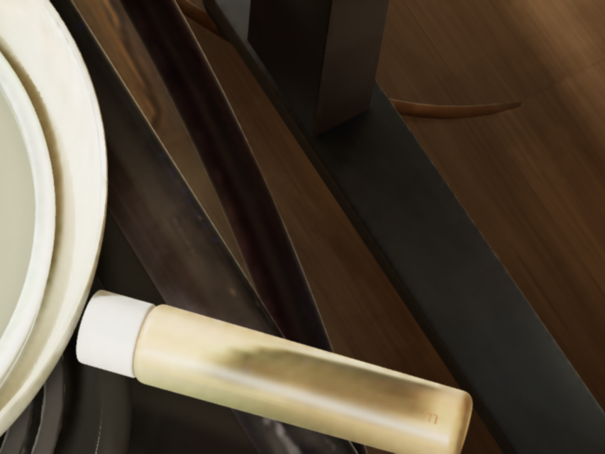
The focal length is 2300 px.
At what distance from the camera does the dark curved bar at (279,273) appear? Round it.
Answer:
3 ft
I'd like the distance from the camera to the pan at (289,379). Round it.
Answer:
3 ft
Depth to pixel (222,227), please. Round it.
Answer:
6 ft
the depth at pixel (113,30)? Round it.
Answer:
7 ft
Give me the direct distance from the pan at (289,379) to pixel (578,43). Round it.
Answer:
4 ft
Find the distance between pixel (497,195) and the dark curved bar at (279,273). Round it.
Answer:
3 ft
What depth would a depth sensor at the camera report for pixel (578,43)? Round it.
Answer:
7 ft
